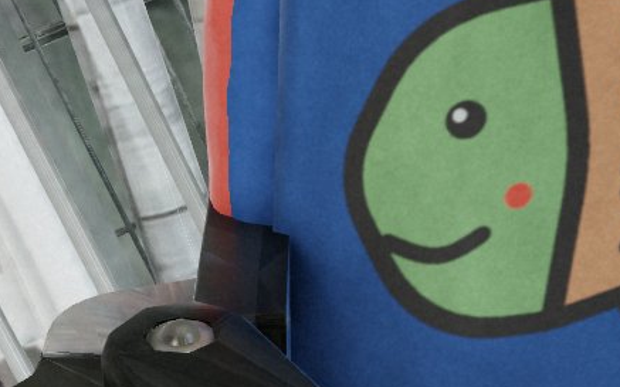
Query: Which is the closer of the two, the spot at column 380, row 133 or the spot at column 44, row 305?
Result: It looks like the spot at column 380, row 133 is nearer.
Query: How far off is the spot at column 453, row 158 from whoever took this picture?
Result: About 13.3 centimeters from the camera.
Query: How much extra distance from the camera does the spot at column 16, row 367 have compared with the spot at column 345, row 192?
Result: Depth difference is 14.0 centimeters.
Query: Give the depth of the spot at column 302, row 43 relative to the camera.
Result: Depth: 13.8 centimeters.
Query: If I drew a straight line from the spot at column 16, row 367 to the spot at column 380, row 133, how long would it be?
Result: The distance is about 15.6 centimeters.
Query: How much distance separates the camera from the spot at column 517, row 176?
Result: Close to 13.3 centimeters.
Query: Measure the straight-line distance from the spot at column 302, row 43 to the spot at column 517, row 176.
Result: Looks like 2.2 centimeters.
